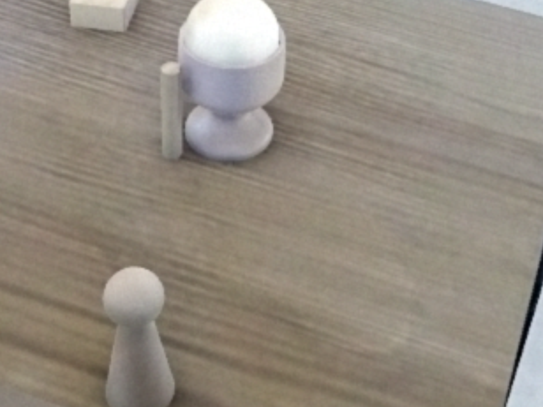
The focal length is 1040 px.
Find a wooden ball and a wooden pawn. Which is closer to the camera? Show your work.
Wooden ball: pixel (217, 25), depth ~ 43.9 cm
Wooden pawn: pixel (141, 362), depth ~ 35.8 cm
Comparison: 35.8 < 43.9
Closer to the camera: wooden pawn
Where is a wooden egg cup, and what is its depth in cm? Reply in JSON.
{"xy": [235, 134], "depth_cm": 47.9}
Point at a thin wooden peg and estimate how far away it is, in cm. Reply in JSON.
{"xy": [175, 81], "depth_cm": 44.8}
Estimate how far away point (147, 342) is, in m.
0.35
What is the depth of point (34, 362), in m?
0.39
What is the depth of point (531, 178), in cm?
49.1
